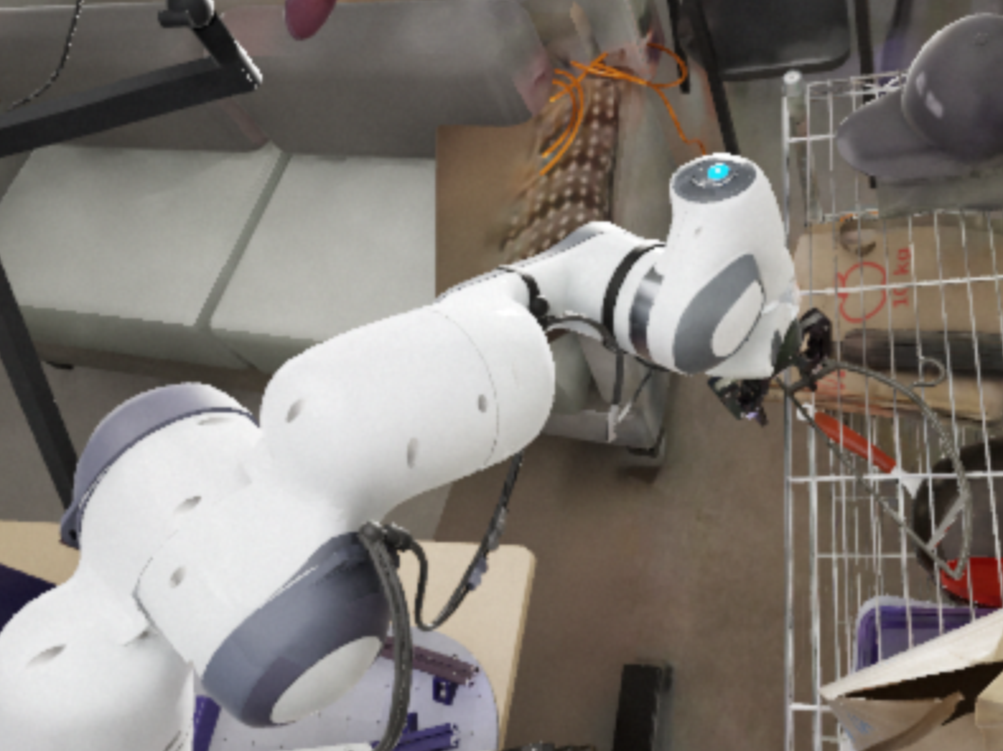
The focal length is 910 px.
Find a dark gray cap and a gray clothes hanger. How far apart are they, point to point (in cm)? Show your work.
Dark gray cap: at (966, 115), depth ≈ 103.2 cm
Gray clothes hanger: at (963, 497), depth ≈ 93.1 cm
Offset across the image ≈ 42.1 cm
Depth offset = 103.2 - 93.1 = 10.1 cm
Total distance = sqrt(offset across the image^2 + depth offset^2) = sqrt(42.1^2 + 10.1^2) = 43.3 cm
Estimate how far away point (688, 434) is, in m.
2.17
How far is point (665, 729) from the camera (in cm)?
187.8
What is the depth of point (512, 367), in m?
0.56
